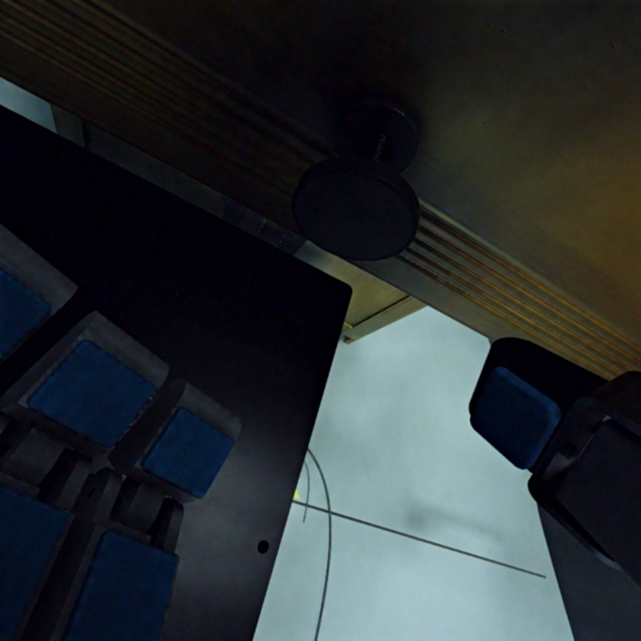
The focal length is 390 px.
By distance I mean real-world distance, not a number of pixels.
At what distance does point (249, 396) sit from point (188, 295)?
114 mm

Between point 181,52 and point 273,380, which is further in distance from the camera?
point 273,380

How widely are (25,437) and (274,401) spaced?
29.2 cm

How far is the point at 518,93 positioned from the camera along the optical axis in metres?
0.108

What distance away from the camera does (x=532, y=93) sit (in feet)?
0.353

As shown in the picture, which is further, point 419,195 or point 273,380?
point 273,380

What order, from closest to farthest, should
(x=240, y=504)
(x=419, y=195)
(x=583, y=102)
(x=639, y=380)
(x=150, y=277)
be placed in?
(x=639, y=380) < (x=583, y=102) < (x=419, y=195) < (x=240, y=504) < (x=150, y=277)

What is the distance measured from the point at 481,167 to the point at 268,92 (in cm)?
7.7

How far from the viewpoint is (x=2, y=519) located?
0.075m

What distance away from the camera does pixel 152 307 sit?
0.355 meters

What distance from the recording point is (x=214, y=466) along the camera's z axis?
0.116m

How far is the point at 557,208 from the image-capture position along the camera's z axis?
0.453ft

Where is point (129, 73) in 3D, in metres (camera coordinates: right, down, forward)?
(-0.069, -0.089, 0.138)

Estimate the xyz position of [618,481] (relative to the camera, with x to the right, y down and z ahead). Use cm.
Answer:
(6.0, 3.2, 7.8)

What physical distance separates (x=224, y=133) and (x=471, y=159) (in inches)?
3.65

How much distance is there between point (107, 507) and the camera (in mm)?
100

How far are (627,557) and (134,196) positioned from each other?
0.423m

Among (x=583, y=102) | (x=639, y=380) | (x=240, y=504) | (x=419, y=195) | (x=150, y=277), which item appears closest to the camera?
(x=639, y=380)

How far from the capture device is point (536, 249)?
0.158 m

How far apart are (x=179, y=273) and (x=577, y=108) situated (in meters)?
0.339

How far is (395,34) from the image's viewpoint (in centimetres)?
10.4

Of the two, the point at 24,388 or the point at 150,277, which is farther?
the point at 150,277

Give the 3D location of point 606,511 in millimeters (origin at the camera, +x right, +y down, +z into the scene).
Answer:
(60, 40, 81)
